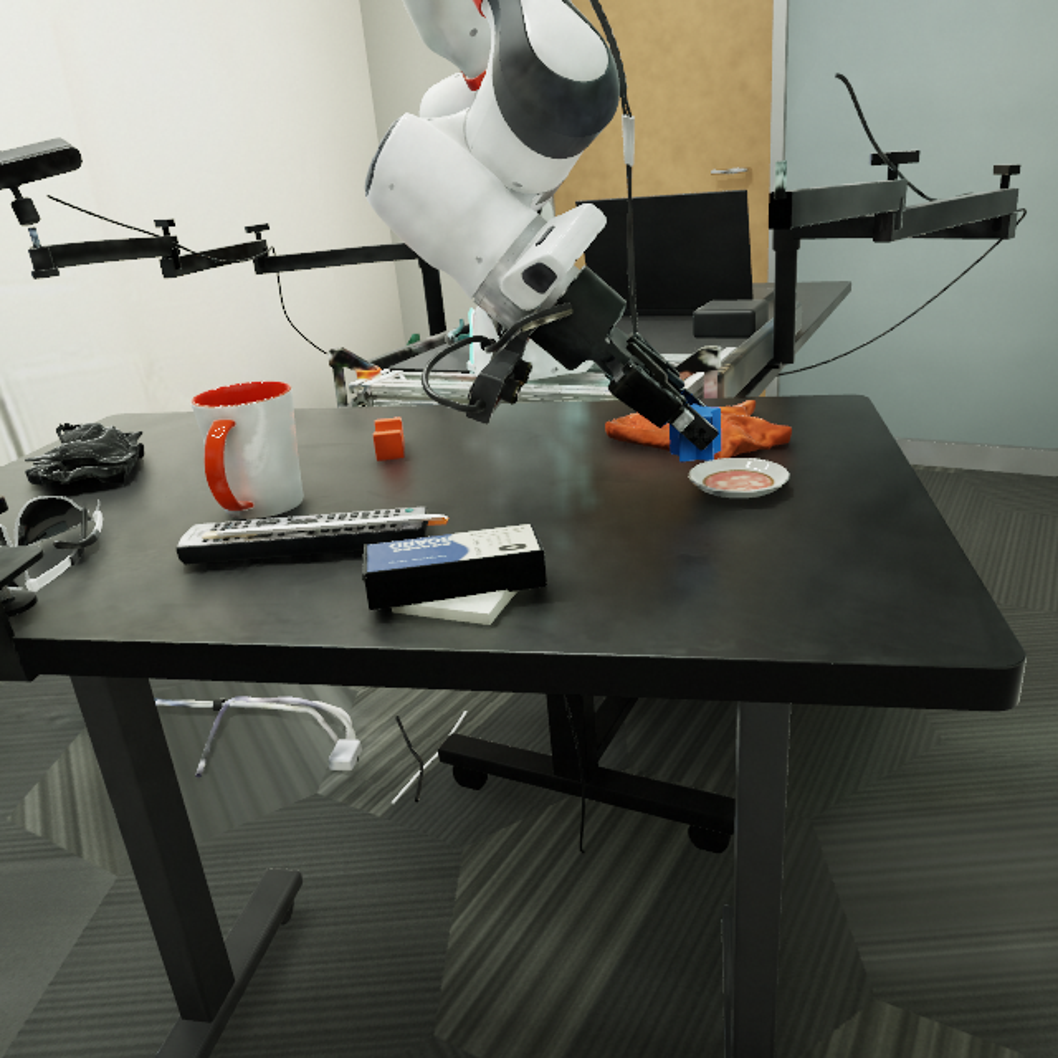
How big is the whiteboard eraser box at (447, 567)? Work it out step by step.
Real span ≈ 12.8 cm
Endpoints: (362, 578), (545, 555)
Span in pixels = √((545 - 362)² + (578 - 555)²) = 184 px
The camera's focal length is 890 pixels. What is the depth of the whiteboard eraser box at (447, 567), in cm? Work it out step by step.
Distance from the camera = focal length × real span / span in pixels = 890 × 12.8 / 184 = 61.9 cm
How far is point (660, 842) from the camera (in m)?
1.57
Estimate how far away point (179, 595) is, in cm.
68.8
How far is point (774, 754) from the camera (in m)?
0.88
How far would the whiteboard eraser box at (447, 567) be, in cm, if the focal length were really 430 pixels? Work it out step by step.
Distance from the camera = focal length × real span / span in pixels = 430 × 12.8 / 184 = 29.9 cm
